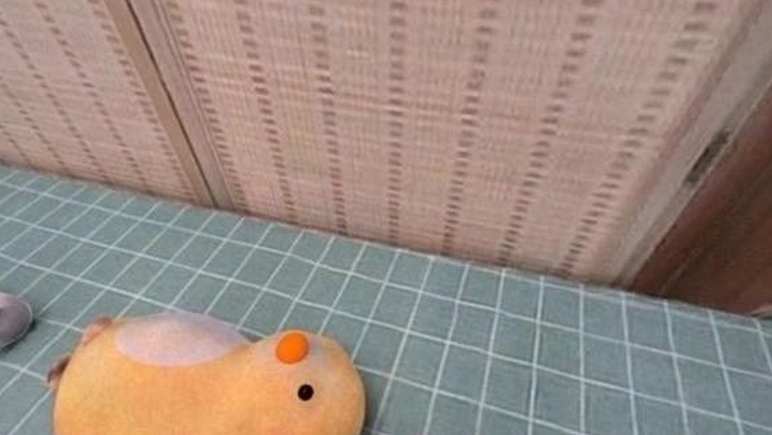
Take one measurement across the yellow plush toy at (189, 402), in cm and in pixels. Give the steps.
Physical size ≈ 18.7 cm
Edge pixels: (57, 399), (364, 406)
Size in the image = √((364 - 57)² + (406 - 399)²) = 307 px
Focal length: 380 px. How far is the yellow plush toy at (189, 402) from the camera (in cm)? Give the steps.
Depth = focal length × physical size / size in the image = 380 × 18.7 / 307 = 23.1 cm
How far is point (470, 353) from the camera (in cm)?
34.4
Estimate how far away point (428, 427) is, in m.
0.30
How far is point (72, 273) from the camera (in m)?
0.41
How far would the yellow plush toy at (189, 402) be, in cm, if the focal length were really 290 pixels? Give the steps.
Depth = focal length × physical size / size in the image = 290 × 18.7 / 307 = 17.7 cm
